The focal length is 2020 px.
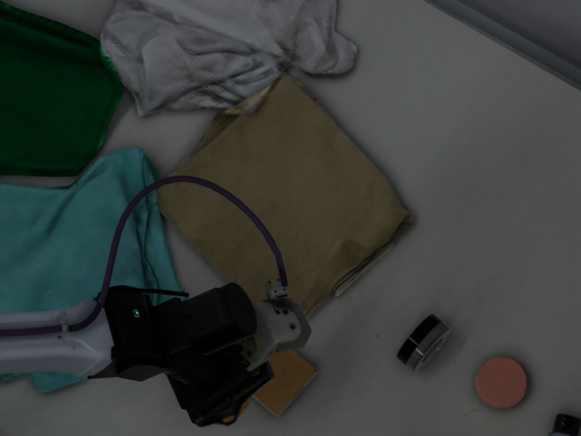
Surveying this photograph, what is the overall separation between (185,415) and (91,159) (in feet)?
1.056

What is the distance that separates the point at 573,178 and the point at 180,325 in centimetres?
56.7

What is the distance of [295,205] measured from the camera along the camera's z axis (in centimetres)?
228.2

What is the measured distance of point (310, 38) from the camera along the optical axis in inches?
92.99

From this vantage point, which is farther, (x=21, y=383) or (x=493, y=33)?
(x=493, y=33)

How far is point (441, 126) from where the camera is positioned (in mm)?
2331

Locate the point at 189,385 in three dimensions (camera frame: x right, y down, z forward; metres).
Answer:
(-0.105, 0.174, 2.095)

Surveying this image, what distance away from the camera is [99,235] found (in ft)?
7.445

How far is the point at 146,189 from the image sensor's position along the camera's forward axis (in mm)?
1968

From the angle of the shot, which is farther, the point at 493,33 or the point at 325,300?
the point at 493,33

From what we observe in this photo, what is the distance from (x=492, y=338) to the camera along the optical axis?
225.1 cm

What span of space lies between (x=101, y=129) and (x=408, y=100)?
35.7cm

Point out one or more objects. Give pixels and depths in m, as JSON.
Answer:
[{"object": "round jar", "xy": [432, 346], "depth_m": 2.196}]

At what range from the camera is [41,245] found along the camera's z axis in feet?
7.444

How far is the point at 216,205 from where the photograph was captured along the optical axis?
2286mm

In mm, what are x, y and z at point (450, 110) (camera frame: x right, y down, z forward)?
(186, -124, 2336)

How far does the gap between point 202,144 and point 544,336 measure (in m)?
0.444
